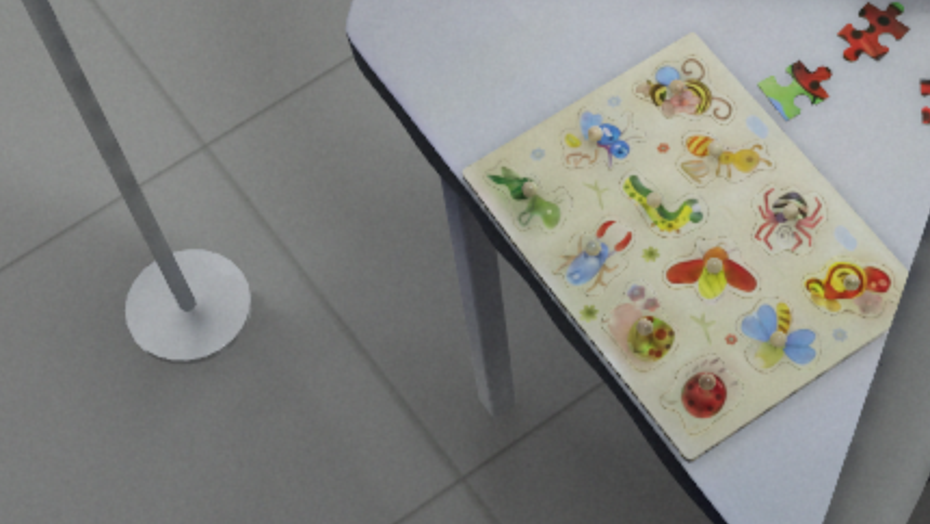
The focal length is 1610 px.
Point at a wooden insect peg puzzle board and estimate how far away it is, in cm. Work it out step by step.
Pixel: (732, 204)
Edge pixels: (579, 327), (800, 150)
Span in the image = sqrt((800 - 579)^2 + (327 - 150)^2) = 283 px
Real span ≈ 22.6 cm
Distance = focal length * real span / span in the image = 1610 * 22.6 / 283 = 128.6 cm
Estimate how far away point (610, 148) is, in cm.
125.2
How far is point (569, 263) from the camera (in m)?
1.21
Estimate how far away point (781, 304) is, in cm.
119.4
